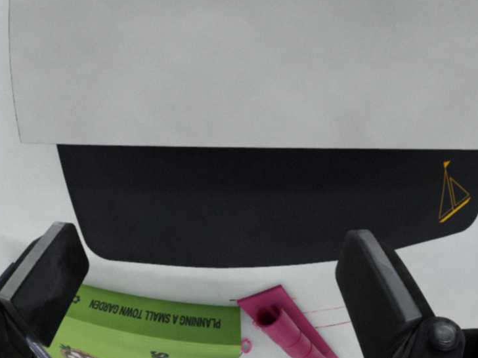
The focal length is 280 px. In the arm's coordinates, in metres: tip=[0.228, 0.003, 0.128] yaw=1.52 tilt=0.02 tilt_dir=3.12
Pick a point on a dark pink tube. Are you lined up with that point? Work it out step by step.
Dark pink tube: pixel (274, 317)
Where the gripper would land: (220, 145)
Gap right in the image ≈ 0.048 m
Gap up in the image ≈ -0.174 m
Image right, in the arm's axes = (cos(yaw), sin(yaw)) = (cos(1.52), sin(1.52)) = (0.051, 0.999)
Image up, in the arm's axes = (-sin(yaw), cos(yaw)) = (-0.999, 0.051)
Move = gap right · image right + gap up · image up = 0.048 · (0.051, 0.999) + (-0.174) · (-0.999, 0.051) = (0.176, 0.039) m
New position = tip + move = (0.228, 0.003) + (0.176, 0.039) = (0.404, 0.042) m
Distance to move = √(0.176² + 0.039²) = 0.180 m
Lined up (within 0.02 m)? 0.180 ≥ 0.02, so no
